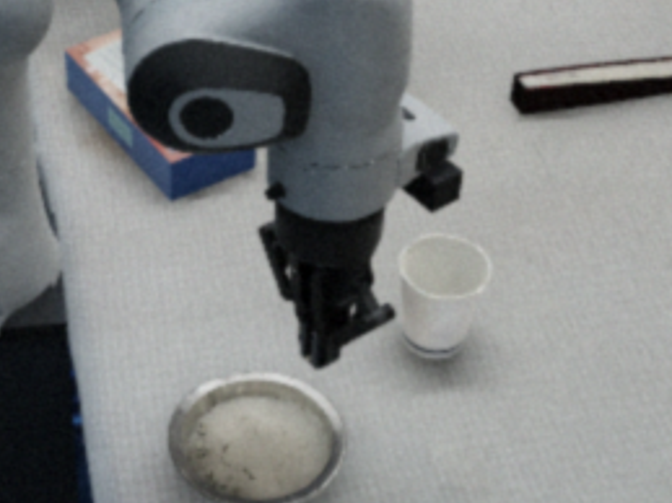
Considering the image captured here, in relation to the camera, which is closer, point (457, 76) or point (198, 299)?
point (198, 299)

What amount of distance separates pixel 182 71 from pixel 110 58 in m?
0.610

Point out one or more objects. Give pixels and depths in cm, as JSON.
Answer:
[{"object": "white cup", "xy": [442, 286], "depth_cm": 134.0}]

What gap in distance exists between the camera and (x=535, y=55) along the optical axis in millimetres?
1641

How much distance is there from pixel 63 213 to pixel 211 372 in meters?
0.233

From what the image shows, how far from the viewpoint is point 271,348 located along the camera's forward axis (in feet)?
4.328

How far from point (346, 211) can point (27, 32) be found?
25.3cm

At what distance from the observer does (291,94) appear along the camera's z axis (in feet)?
3.057

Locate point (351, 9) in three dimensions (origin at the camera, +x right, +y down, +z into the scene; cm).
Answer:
(0.9, -14.1, 91.2)

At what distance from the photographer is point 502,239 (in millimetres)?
1436

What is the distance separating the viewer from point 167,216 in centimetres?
142.6

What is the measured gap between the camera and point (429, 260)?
1.323 m

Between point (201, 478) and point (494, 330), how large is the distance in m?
0.316

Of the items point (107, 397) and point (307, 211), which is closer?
point (307, 211)

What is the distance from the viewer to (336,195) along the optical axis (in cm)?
100.3

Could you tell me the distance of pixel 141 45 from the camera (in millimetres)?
934

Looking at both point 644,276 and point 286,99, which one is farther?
point 644,276

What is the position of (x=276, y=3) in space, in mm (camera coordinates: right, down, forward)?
(-35, -145, 918)
